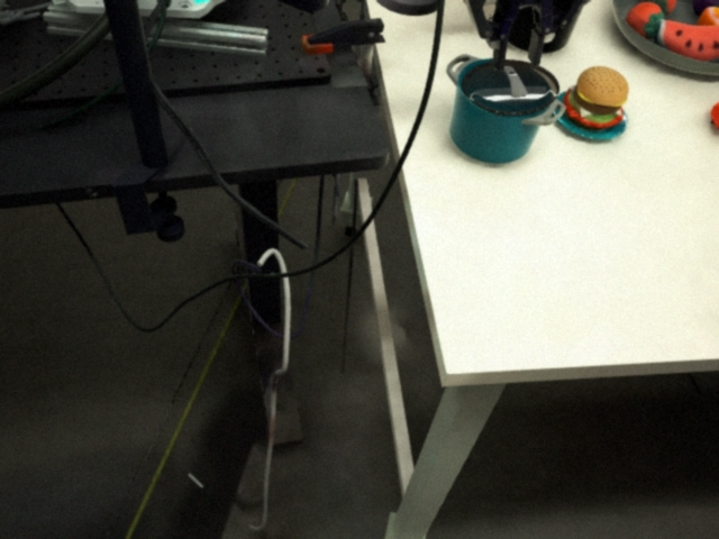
The small teal plate at (621, 128) closer than 1 meter to the lens? (yes/no)

yes

For the log: distance between the teal pot at (502, 147) and pixel (94, 249), in m? Digits only.

1.2

nearer the camera? pixel (290, 199) or the toy hamburger at (595, 83)

toy hamburger at (595, 83)

Quick check: how far is the small teal plate at (621, 128) from pixel (697, 498), in m? Digits only.

0.9

